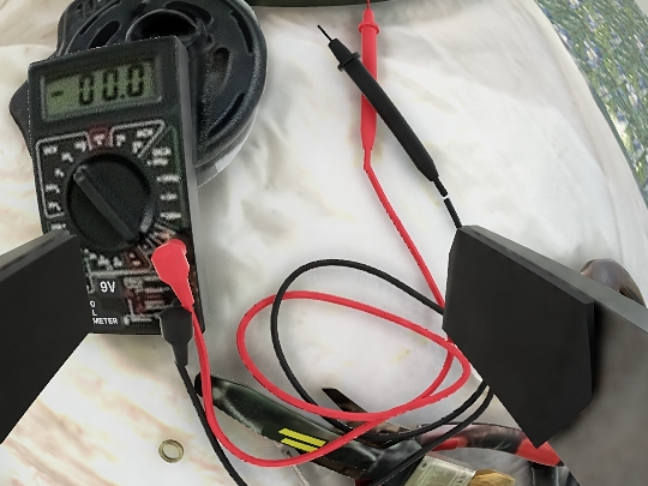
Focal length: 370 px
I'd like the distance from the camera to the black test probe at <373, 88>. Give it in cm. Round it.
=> 18 cm
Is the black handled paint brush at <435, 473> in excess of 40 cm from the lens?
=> no
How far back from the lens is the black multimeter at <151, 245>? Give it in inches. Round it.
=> 5 in
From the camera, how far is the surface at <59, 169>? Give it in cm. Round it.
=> 12 cm
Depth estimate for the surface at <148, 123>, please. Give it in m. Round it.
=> 0.12 m
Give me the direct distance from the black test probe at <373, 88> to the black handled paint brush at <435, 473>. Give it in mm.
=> 194 mm
